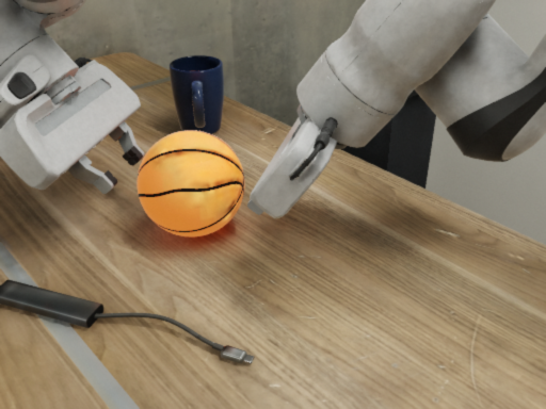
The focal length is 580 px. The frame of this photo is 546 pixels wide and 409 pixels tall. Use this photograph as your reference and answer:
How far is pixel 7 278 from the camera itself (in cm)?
61.0

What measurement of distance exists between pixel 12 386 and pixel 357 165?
1.700 ft

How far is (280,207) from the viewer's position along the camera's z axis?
517 millimetres

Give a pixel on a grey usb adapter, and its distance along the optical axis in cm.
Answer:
(74,310), 54.9 cm

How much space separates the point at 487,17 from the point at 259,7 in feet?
3.380

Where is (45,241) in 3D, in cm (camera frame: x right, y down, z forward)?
(-26.1, 4.2, 66.8)

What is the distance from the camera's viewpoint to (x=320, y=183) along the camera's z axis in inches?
30.63

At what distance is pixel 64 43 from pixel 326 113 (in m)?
0.876

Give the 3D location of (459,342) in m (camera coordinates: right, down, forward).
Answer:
(0.168, 0.124, 0.526)

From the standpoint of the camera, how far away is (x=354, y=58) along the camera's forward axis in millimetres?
498

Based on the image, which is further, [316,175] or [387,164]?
[387,164]

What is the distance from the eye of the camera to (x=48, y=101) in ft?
1.988

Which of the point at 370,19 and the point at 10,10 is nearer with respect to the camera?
the point at 370,19

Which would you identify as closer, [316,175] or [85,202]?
[316,175]

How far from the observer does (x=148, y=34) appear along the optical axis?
1.322 metres

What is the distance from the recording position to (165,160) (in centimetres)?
60.7

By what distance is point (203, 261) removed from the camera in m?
0.633

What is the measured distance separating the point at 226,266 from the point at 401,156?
61.6 centimetres

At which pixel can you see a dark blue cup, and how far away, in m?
[194,74], 0.844 m

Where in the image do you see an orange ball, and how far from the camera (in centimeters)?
[192,183], 59.9 centimeters
